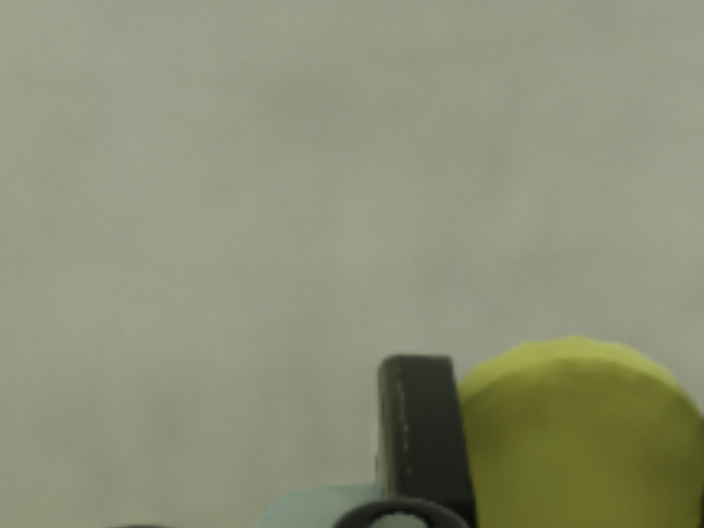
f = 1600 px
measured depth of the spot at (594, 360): 16.7 centimetres
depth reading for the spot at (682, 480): 17.4 centimetres
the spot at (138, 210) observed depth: 33.9 centimetres
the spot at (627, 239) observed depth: 34.0 centimetres
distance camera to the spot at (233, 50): 32.5 centimetres
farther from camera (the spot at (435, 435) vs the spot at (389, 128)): The spot at (389, 128)
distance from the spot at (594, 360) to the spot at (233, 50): 17.4 centimetres
